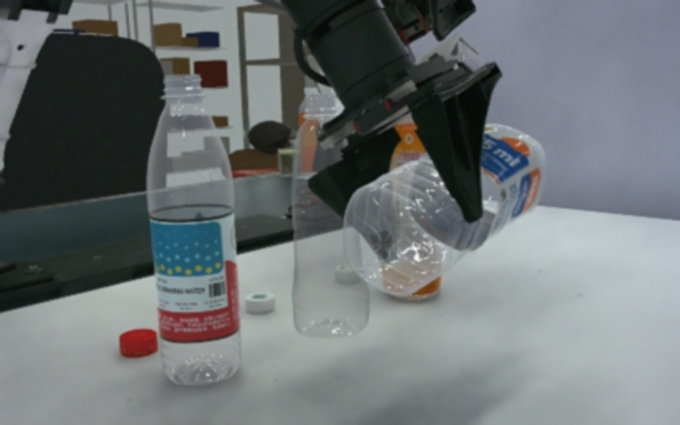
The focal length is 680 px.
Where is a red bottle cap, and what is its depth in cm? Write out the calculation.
Position in the image: (142, 339)
Opposite edges: (119, 345), (157, 340)
Size in pixels = √((157 - 119)² + (345 - 340)²) = 38 px
True size ≈ 3.1 cm
Distance = focal length · true size / size in pixels = 680 · 3.1 / 38 = 55.5 cm
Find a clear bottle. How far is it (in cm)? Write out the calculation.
Position in the image: (191, 290)
Opposite edges: (181, 74), (204, 383)
Size in pixels = √((204 - 181)² + (383 - 74)²) = 310 px
True size ≈ 22.4 cm
Distance = focal length · true size / size in pixels = 680 · 22.4 / 310 = 49.1 cm
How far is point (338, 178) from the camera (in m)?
0.461
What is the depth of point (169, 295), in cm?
49.2
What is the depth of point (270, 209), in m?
1.207
